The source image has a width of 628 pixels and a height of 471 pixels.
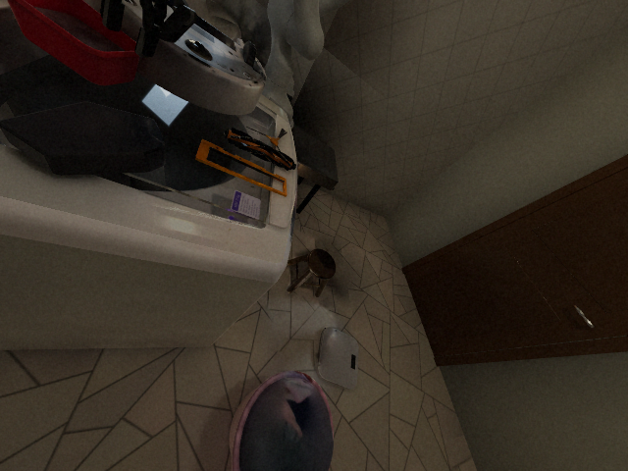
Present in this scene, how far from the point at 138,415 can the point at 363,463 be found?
110.6 cm

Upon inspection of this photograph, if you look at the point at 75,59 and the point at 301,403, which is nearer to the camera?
the point at 75,59

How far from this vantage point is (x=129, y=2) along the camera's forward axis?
0.338 m

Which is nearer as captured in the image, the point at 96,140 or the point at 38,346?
the point at 96,140

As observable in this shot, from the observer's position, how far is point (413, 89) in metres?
1.500

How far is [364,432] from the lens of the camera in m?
1.125

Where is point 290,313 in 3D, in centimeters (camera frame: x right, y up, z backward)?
(-15.0, -50.6, -127.3)

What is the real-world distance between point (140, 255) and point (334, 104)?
1699mm

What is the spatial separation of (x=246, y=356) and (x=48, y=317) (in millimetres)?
773

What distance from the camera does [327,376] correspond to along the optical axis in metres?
1.151

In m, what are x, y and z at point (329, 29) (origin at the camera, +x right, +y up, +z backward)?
(0.094, 1.266, -1.209)

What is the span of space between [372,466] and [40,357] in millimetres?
1560

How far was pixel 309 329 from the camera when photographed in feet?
4.209

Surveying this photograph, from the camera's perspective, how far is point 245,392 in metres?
0.945

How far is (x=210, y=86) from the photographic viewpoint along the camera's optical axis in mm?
407

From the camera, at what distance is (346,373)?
48.13 inches

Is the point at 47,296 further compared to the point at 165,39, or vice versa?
the point at 47,296
